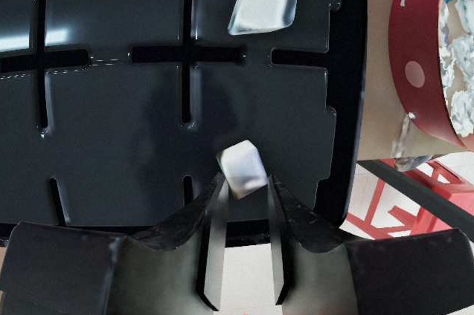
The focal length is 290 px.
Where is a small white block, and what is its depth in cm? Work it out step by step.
Pixel: (242, 166)
Edge pixels: (233, 145), (252, 191)
Size in pixels = √((252 - 233)² + (191 - 145)²) = 50 px
True size ≈ 2.5 cm
Distance from the camera = focal length × true size / size in pixels = 290 × 2.5 / 50 = 14.5 cm
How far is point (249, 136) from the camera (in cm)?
15.5
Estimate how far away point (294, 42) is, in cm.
14.8
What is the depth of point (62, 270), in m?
0.029
